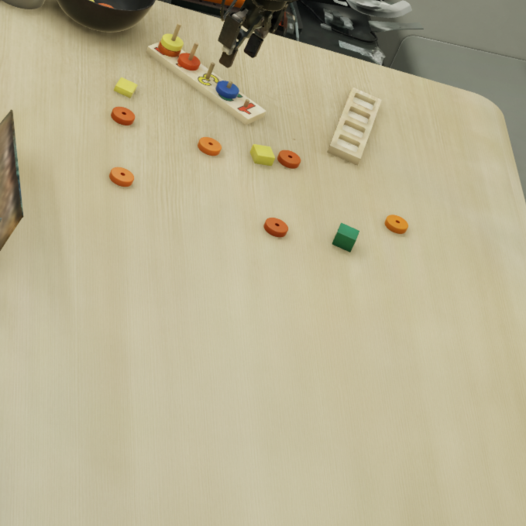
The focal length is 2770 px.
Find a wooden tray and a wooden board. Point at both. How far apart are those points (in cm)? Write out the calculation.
Wooden tray: pixel (352, 149), depth ≈ 446.1 cm
Wooden board: pixel (201, 80), depth ≈ 444.0 cm
Gap in the image plane ≈ 26.4 cm
Depth gap = 446.1 − 444.0 = 2.1 cm
Distance = √(gap in the image plane² + depth gap²) = √(26.4² + 2.1²) = 26.5 cm
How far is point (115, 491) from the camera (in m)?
3.53
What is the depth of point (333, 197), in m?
4.32
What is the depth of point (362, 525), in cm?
366.7
